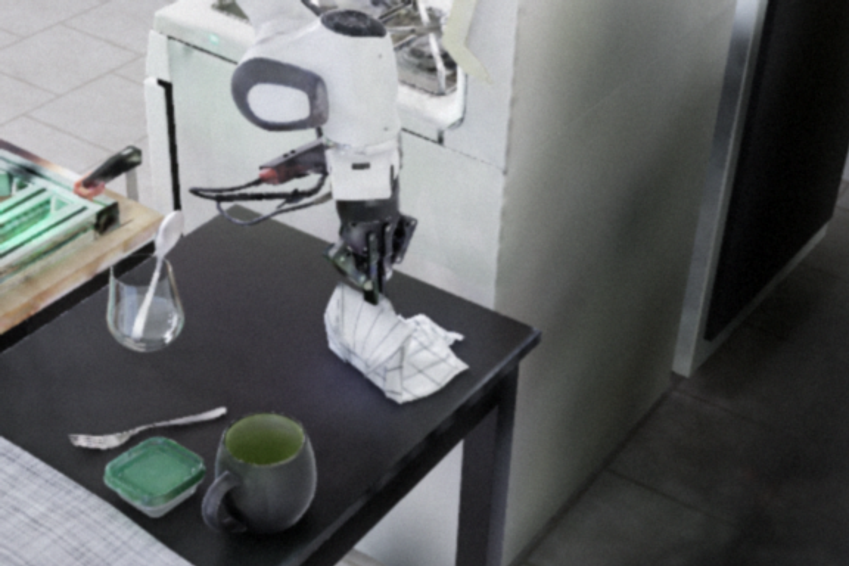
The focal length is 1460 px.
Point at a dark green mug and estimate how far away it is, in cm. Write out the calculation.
Pixel: (261, 482)
Endpoints: (258, 411), (258, 533)
Apparent size = 533 - 411 = 122 px
True size: about 13.0 cm
Distance from the camera = focal length * true size / apparent size = 1460 * 13.0 / 122 = 155.6 cm
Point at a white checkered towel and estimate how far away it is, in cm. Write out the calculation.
Pixel: (398, 369)
Endpoints: (325, 314), (450, 379)
Apparent size = sqrt((450 - 325)^2 + (379 - 314)^2) = 141 px
True size: about 17.5 cm
Distance from the camera = focal length * true size / apparent size = 1460 * 17.5 / 141 = 181.2 cm
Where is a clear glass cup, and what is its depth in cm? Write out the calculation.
Pixel: (154, 308)
Endpoints: (145, 253), (145, 352)
Apparent size = 352 - 253 = 99 px
True size: about 12.1 cm
Distance from the camera = focal length * true size / apparent size = 1460 * 12.1 / 99 = 178.4 cm
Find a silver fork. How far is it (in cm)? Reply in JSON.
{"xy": [114, 439], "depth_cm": 167.5}
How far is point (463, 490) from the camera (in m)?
2.06
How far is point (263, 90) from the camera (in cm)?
156.5
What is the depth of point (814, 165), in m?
3.17
